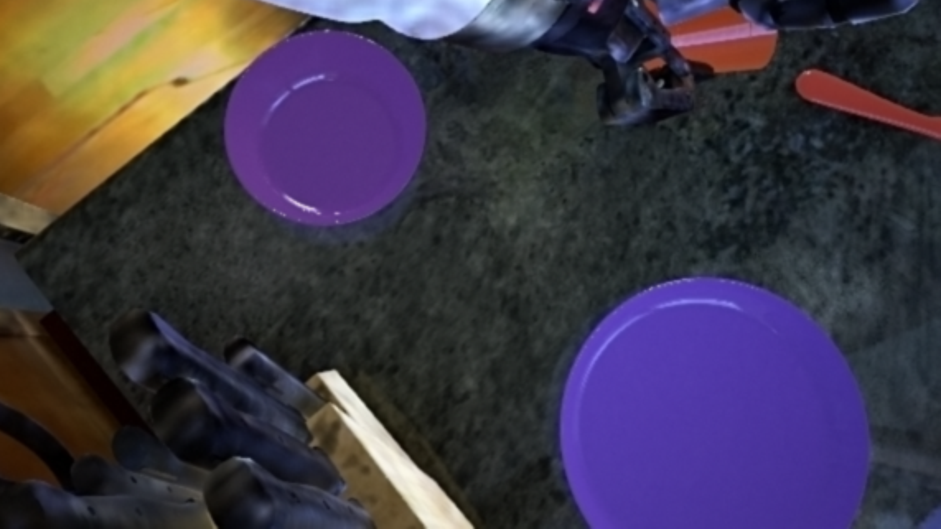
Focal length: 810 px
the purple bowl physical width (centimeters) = 12.0
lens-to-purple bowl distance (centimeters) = 53.0
